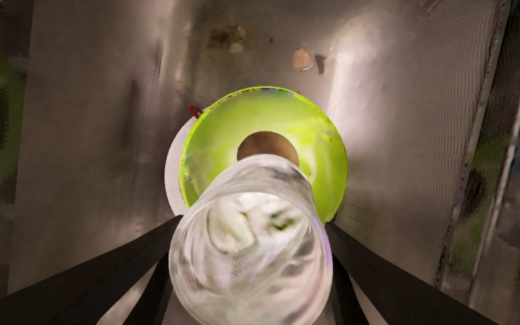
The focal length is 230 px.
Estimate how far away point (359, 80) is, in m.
0.278
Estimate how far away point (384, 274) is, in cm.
6.6
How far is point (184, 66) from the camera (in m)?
0.279
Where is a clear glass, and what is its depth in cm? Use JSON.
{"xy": [273, 220], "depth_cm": 20.4}
